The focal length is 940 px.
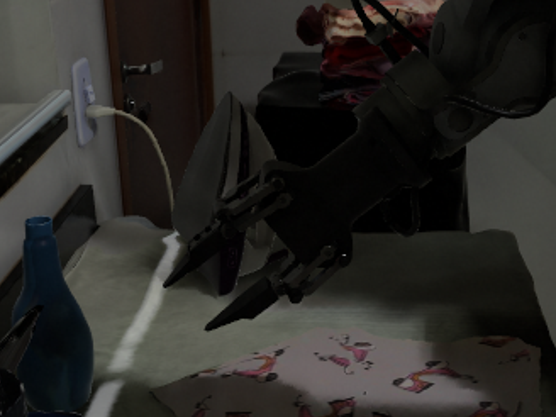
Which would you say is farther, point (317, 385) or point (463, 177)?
point (463, 177)

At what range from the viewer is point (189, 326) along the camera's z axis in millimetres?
1113

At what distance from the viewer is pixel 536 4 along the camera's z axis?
0.62m

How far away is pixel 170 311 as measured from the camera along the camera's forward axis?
1.15m

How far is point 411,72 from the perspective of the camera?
0.64 metres

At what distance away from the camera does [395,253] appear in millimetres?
1304

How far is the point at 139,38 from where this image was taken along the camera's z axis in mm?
1768

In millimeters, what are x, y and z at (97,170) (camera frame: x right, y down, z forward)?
(-284, -60, 1470)

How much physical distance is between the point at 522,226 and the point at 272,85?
1.24 metres

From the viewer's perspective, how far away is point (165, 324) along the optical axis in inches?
44.06

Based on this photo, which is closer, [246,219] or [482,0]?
[482,0]

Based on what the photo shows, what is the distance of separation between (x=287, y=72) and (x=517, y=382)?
0.78m

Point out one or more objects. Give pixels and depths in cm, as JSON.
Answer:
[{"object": "white wall socket", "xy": [80, 105], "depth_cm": 135.4}, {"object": "pale pink printed garment", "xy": [285, 395], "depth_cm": 95.5}]

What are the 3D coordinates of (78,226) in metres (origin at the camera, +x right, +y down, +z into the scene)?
(-0.281, 0.025, 1.313)

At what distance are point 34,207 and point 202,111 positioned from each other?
1.28m

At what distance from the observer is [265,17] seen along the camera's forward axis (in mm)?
2385

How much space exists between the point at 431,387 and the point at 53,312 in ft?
1.28
